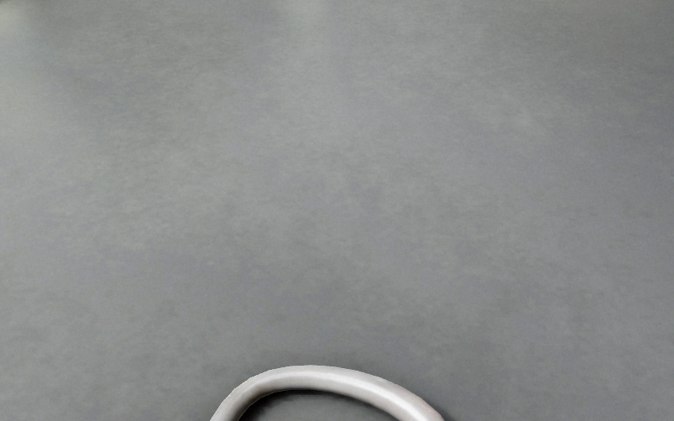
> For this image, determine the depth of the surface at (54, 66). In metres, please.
0.256 m
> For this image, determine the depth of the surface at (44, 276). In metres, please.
0.181 m
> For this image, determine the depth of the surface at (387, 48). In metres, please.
0.260 m
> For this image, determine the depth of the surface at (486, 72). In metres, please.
0.246 m
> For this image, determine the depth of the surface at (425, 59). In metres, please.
0.253 m
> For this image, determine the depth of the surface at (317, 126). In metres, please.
0.225 m
